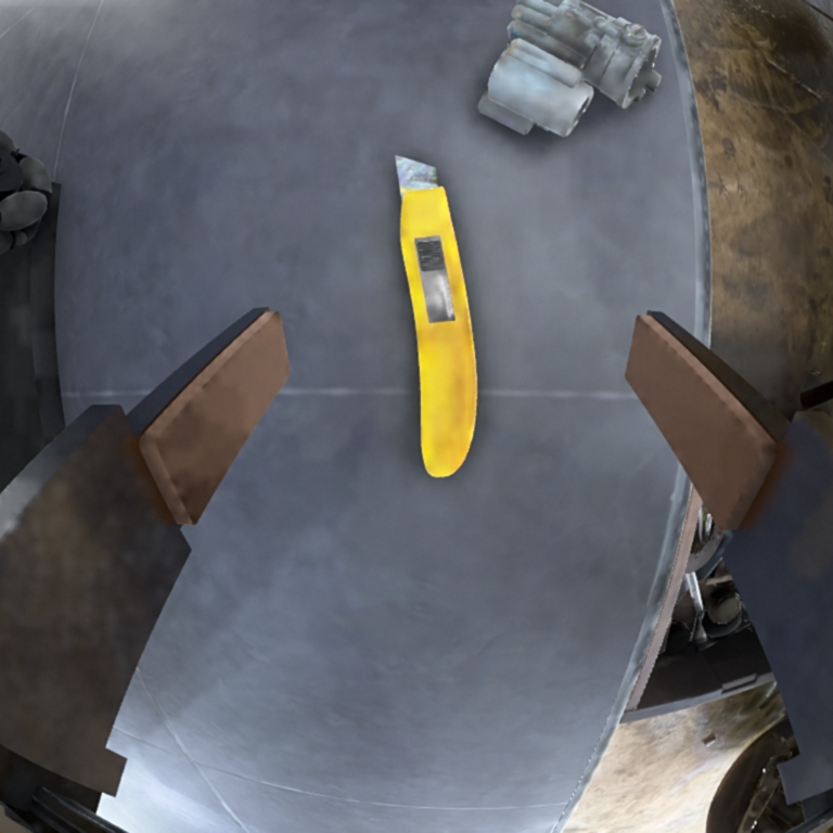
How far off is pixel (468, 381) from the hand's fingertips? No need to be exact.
around 10 centimetres

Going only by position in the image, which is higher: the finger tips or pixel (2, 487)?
the finger tips

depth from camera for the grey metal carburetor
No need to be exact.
around 13 centimetres

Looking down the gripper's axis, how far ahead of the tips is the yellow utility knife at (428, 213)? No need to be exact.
around 11 centimetres

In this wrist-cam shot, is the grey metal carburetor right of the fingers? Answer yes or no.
yes

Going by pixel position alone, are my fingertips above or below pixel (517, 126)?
below

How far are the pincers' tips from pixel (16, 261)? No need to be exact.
around 31 centimetres

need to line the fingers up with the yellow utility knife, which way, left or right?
left

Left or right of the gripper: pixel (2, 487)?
left

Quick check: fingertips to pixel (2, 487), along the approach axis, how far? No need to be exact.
around 5 centimetres

